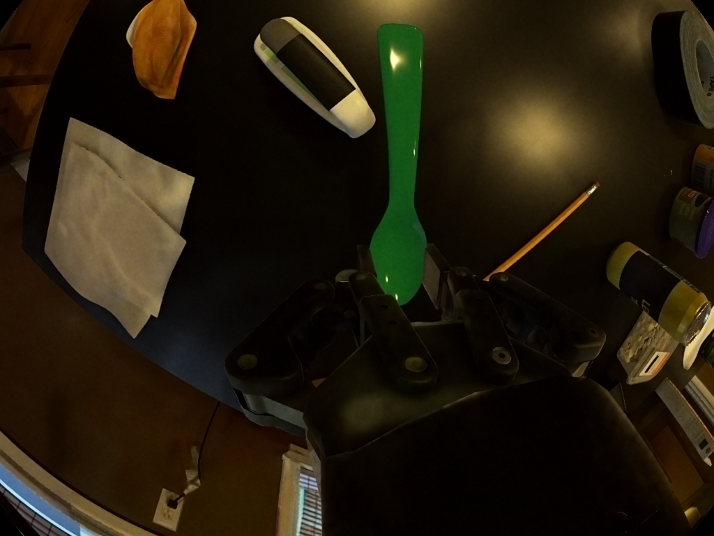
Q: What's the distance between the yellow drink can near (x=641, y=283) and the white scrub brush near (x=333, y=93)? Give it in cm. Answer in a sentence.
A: I'd say 34.6 centimetres.
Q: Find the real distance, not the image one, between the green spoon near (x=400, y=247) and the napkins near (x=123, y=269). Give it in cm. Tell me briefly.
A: 28.6 centimetres
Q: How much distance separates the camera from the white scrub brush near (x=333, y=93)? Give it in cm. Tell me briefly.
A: Somewhere near 14.1 centimetres.
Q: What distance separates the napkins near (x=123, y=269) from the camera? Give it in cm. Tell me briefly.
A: Around 24.7 centimetres.
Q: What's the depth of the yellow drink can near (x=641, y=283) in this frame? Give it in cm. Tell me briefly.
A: Somewhere near 21.3 centimetres.
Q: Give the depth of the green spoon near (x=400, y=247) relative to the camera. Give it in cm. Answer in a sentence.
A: I'd estimate 16.7 centimetres.
